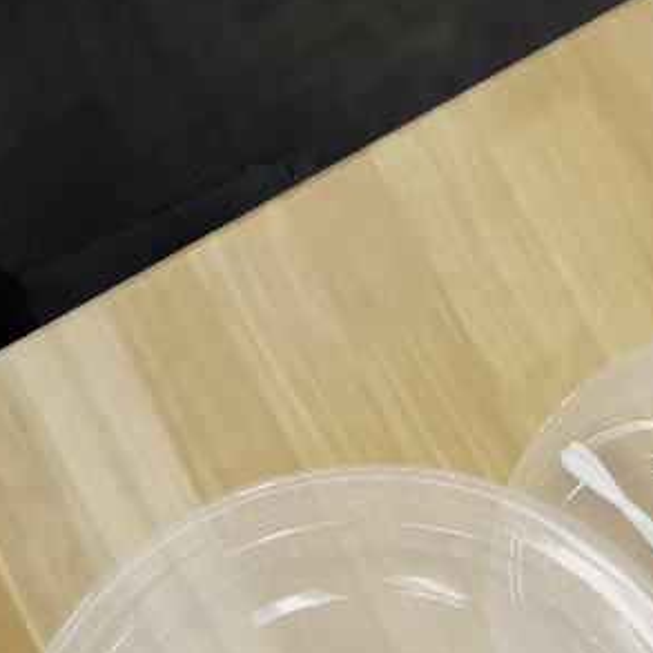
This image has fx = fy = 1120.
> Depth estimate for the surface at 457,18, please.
108 centimetres.
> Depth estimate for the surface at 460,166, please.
29 centimetres.
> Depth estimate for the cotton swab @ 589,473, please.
26 centimetres.
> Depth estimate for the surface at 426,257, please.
29 centimetres.
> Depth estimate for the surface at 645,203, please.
28 centimetres.
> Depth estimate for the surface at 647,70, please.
29 centimetres.
